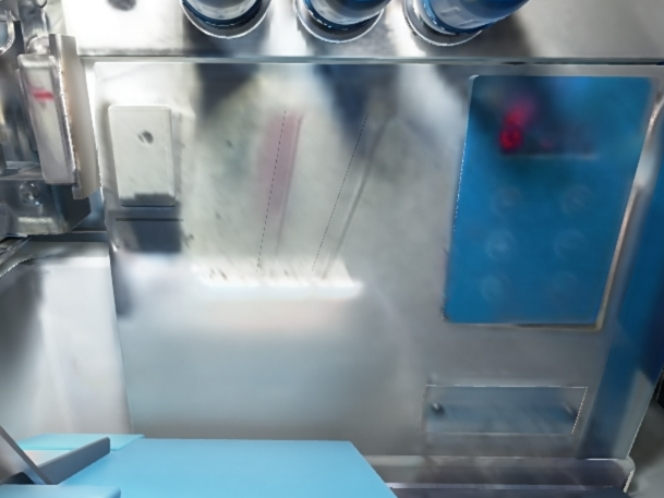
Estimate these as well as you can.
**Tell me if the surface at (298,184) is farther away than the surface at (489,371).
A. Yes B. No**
B

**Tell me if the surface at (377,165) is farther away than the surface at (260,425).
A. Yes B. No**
B

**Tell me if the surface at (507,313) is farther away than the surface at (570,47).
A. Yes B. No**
A

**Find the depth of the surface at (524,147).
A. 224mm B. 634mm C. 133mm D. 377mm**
C

